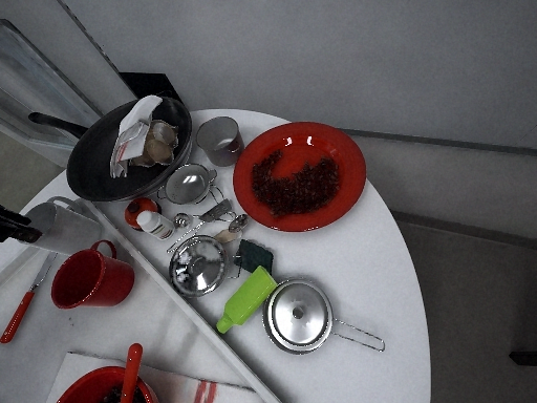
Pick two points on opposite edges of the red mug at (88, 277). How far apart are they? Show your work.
Physical size: about 10.3 cm
Edges: (75, 253), (104, 307)
Size in pixels = sqrt((104 - 75)^2 + (307 - 253)^2) = 61 px
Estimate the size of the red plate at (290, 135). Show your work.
Physical size: about 25.7 cm
Edges: (232, 176), (366, 176)
Size in pixels = 366 - 232 = 134 px
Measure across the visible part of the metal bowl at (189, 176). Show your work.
Physical size: about 9.2 cm
Edges: (179, 204), (194, 163)
Size in pixels = sqrt((194 - 179)^2 + (204 - 163)^2) = 44 px
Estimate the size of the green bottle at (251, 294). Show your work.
Physical size: about 11.4 cm
Edges: (219, 330), (269, 274)
Size in pixels = sqrt((269 - 219)^2 + (330 - 274)^2) = 75 px
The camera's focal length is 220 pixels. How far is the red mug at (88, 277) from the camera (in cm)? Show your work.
Depth = focal length * physical size / size in pixels = 220 * 10.3 / 61 = 37.1 cm
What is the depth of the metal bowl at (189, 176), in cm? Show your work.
Depth = focal length * physical size / size in pixels = 220 * 9.2 / 44 = 46.0 cm
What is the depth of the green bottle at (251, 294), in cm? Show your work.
Depth = focal length * physical size / size in pixels = 220 * 11.4 / 75 = 33.4 cm
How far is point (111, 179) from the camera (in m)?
0.556
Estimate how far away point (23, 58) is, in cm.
91.7
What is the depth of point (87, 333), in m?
0.391
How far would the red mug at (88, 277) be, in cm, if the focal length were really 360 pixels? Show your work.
Depth = focal length * physical size / size in pixels = 360 * 10.3 / 61 = 60.8 cm
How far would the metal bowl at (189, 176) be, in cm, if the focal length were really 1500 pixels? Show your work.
Depth = focal length * physical size / size in pixels = 1500 * 9.2 / 44 = 313.6 cm
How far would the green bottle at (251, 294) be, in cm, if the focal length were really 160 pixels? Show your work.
Depth = focal length * physical size / size in pixels = 160 * 11.4 / 75 = 24.3 cm
